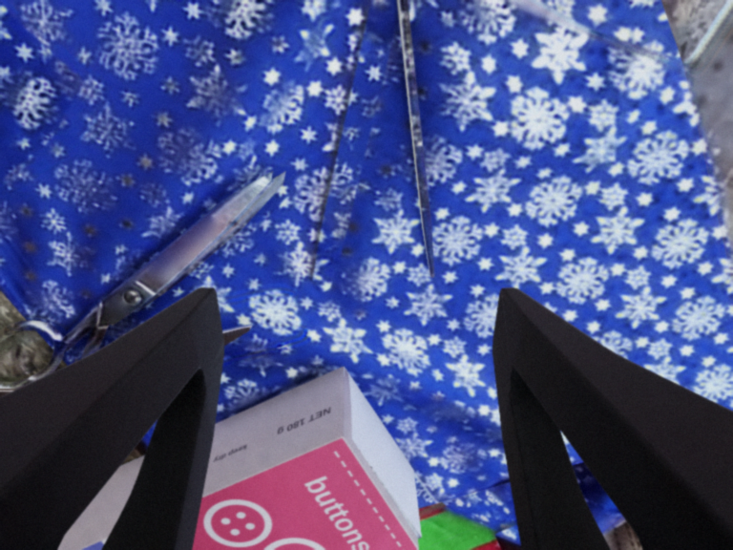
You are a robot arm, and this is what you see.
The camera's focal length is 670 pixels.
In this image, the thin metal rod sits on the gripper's right.
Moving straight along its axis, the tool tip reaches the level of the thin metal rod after 7.5 in.
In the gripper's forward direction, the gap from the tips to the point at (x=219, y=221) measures 7.1 in.
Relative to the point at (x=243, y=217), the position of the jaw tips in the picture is lower.
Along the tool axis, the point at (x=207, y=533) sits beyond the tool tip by 4.4 in.
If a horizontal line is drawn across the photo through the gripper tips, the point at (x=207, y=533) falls below it.
